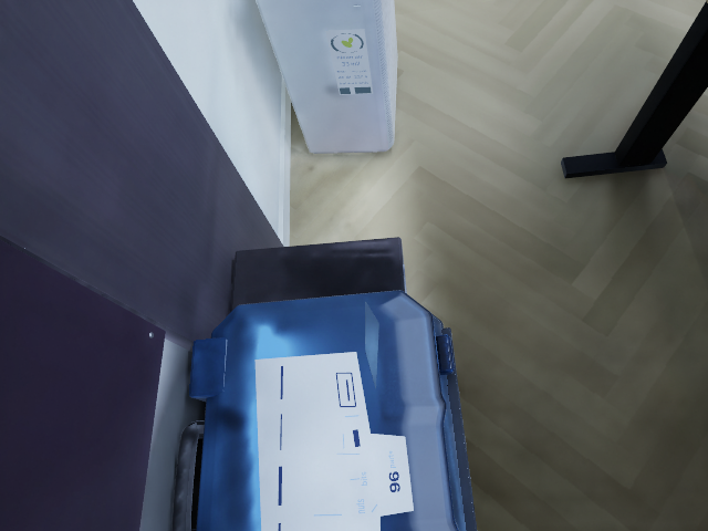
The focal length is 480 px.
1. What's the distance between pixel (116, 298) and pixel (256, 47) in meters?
0.793 m.
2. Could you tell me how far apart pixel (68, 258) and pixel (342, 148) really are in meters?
0.875 m.
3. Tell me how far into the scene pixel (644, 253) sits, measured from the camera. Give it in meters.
0.989 m.
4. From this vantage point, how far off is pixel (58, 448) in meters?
0.334 m.
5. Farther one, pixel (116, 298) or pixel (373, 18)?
Pixel (373, 18).
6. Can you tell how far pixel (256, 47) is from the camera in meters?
1.031 m.
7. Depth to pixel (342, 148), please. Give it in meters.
1.167 m.
